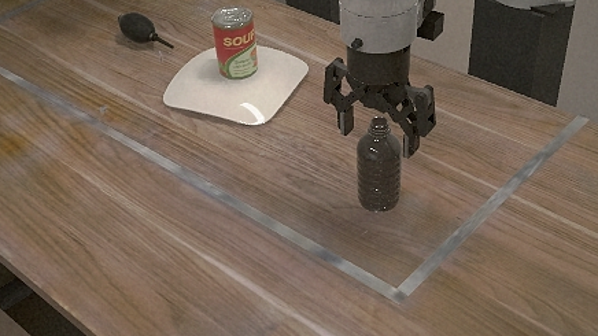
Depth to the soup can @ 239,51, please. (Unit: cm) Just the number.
125.6
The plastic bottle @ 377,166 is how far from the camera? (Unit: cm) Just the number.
101.4
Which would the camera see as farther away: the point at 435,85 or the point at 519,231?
point at 435,85
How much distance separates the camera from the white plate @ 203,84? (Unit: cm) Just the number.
129.4
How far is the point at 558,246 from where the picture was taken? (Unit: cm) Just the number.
101.1
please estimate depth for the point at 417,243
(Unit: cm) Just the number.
102.8
